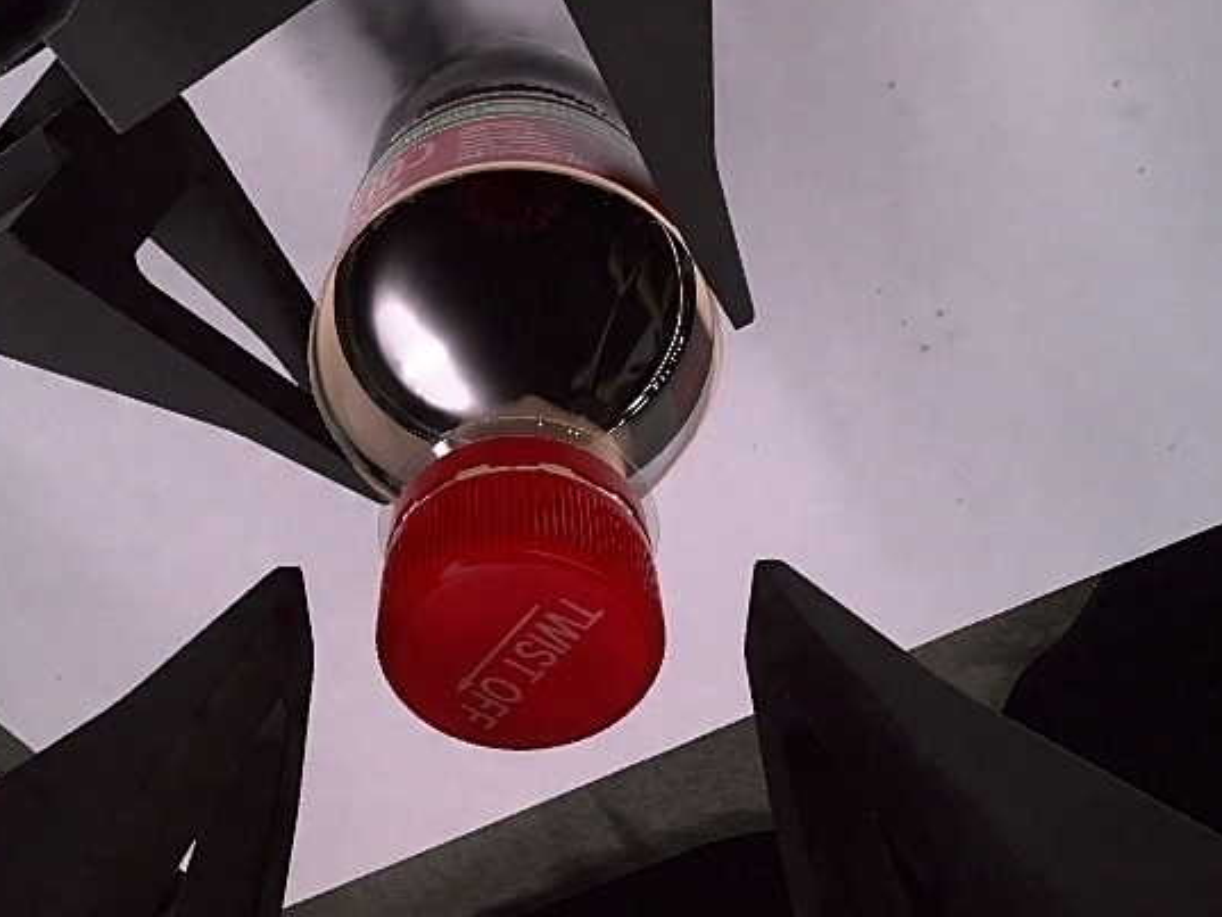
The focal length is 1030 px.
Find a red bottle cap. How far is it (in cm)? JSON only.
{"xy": [515, 588], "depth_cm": 9.8}
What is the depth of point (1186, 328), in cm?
26.3
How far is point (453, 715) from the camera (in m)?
0.107
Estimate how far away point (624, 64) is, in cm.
11.6
